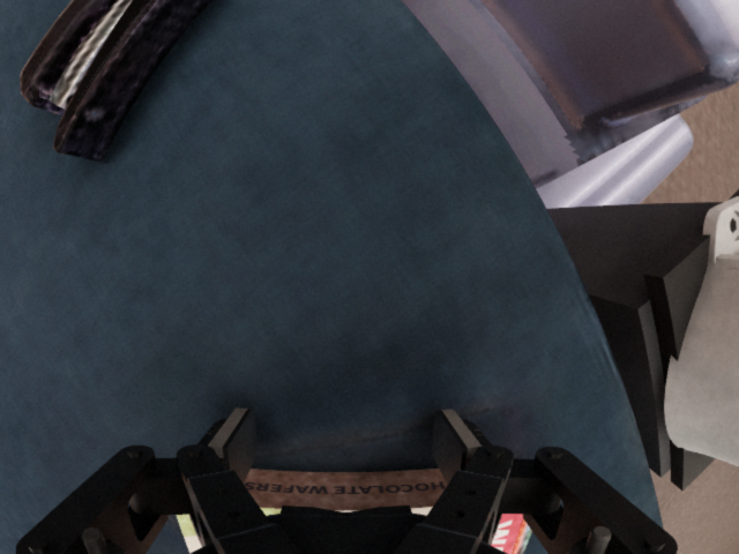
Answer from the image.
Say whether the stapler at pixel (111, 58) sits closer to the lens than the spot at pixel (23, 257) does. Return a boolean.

True

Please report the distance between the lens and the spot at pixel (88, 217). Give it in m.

0.126 m.

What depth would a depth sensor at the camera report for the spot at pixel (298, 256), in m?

0.135 m.

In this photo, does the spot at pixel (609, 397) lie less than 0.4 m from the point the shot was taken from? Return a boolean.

True

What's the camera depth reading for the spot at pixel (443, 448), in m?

0.126 m.

